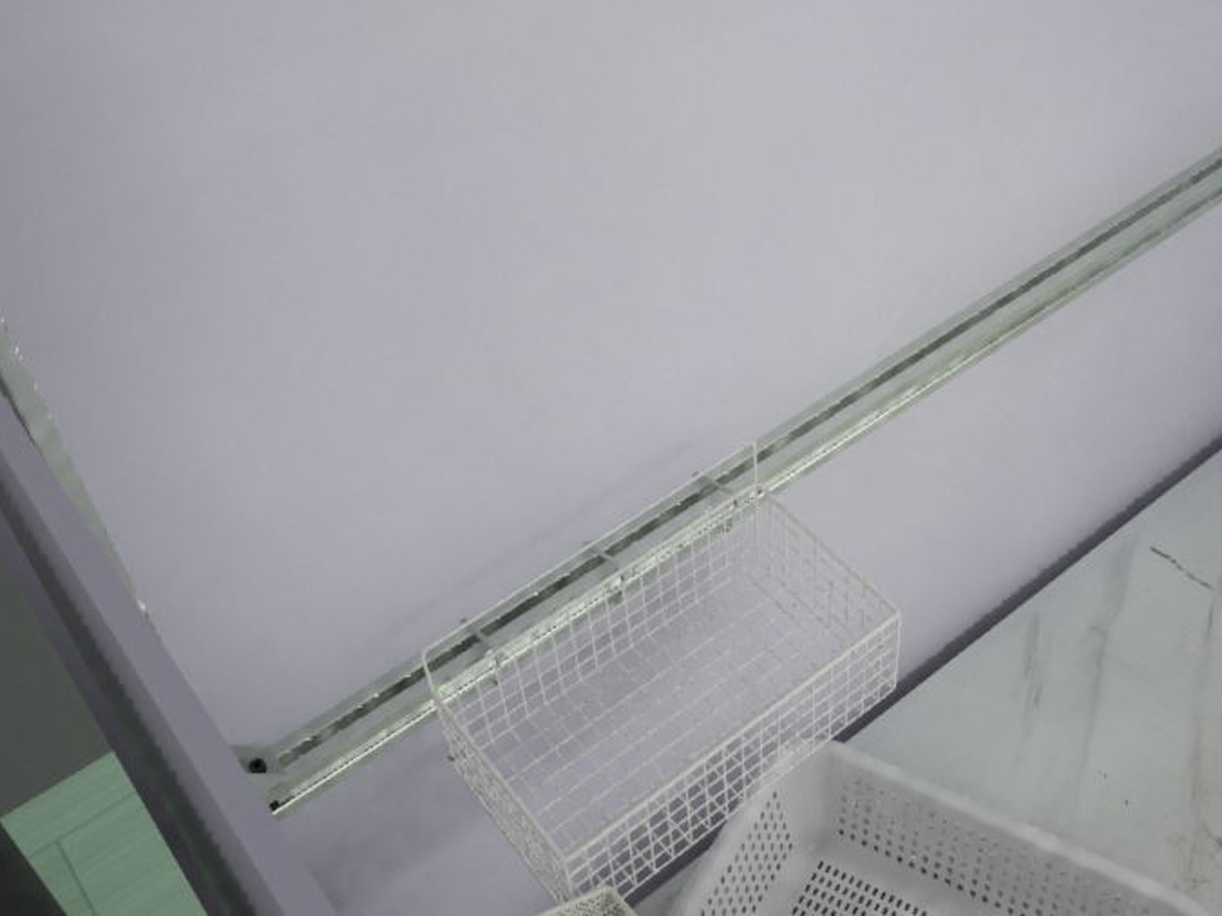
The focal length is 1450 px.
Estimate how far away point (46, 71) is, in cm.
59.6
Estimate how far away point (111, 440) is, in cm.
70.2
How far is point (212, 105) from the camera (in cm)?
65.0
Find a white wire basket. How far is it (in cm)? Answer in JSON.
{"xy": [560, 857], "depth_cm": 79.9}
